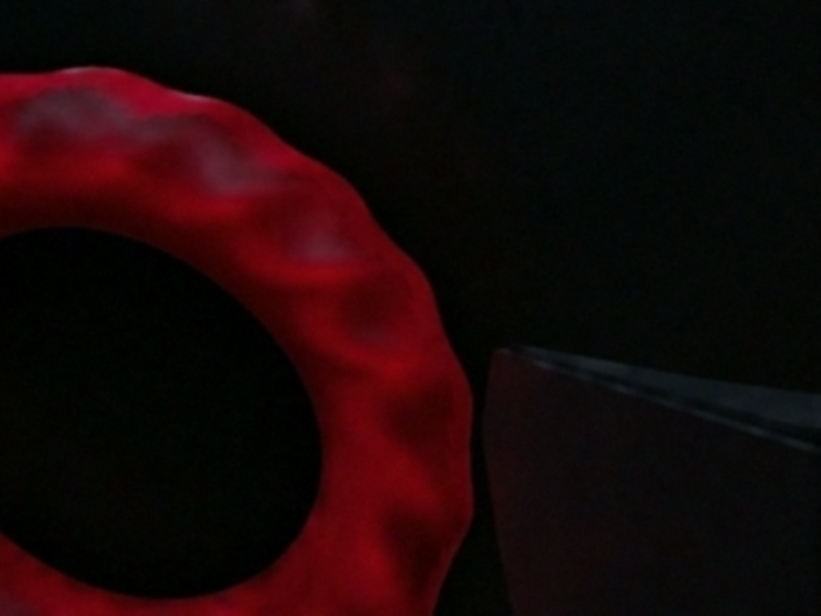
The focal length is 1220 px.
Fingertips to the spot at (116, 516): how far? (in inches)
1.6 inches
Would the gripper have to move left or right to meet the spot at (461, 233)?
right
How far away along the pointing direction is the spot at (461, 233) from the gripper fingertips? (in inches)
1.1 inches
